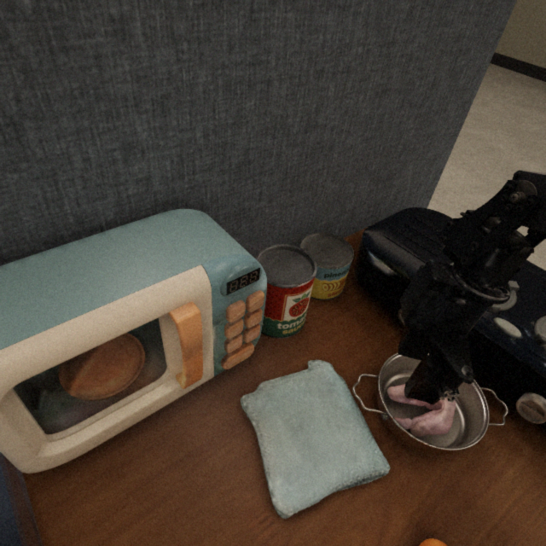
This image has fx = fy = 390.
The real-world distance between the point at column 258, row 514 and the light blue folded cloth at pixel column 289, row 414 is approximately 8.6 centimetres.
The real-world distance between the point at column 445, row 358 and the point at column 103, row 137 is approximately 28.6 centimetres.
The real-world distance between the point at column 181, row 303 and the point at column 132, row 99 is approximately 15.1 centimetres.
The real-world distance between the point at column 327, row 301 and the point at column 142, row 511 is approximately 28.9 centimetres.
